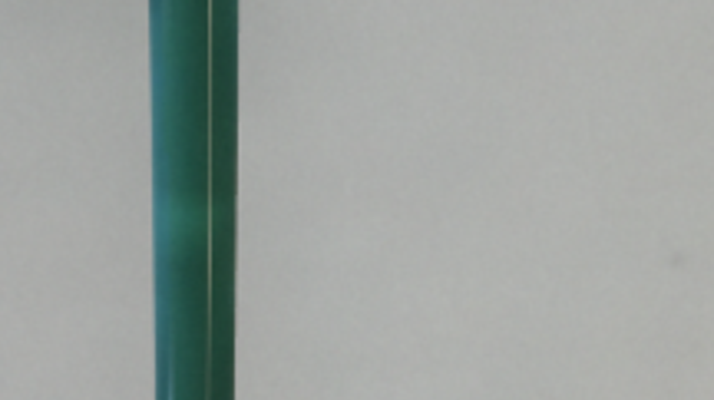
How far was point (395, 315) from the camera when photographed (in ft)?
0.682

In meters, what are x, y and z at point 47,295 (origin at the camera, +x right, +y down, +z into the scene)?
(-0.059, 0.018, 0.197)

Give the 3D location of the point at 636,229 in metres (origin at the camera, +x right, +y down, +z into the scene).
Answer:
(0.051, 0.006, 0.209)

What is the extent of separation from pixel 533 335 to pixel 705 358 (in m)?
0.034

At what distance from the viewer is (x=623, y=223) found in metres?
0.209

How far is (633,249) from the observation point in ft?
0.690

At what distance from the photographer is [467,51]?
7.71 inches

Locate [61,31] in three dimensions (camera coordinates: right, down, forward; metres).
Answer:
(-0.052, -0.030, 0.185)

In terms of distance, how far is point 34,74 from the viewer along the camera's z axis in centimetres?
18.6

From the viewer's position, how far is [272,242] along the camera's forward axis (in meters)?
0.201

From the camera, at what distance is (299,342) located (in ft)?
0.678

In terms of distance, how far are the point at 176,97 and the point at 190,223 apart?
13mm

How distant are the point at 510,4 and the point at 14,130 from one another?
0.091m

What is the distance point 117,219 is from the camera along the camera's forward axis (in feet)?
0.641

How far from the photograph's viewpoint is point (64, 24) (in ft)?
0.605

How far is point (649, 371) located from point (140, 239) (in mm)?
102

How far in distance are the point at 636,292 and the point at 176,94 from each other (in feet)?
0.441
